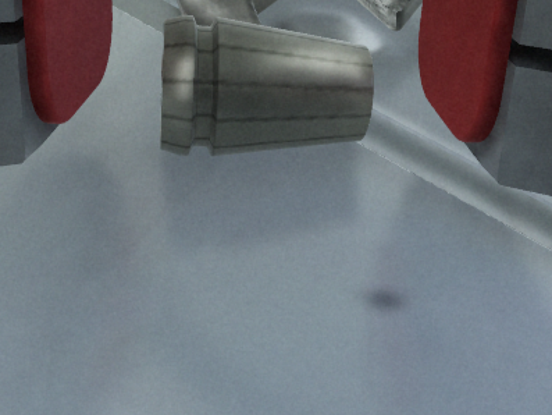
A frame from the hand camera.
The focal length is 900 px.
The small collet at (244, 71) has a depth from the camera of 5.4 in.
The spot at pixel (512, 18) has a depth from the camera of 4.2 in.
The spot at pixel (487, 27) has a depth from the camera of 4.3 in.
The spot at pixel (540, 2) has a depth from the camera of 4.0 in.
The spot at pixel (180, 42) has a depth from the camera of 5.4 in.
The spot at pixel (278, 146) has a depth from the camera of 5.7 in.
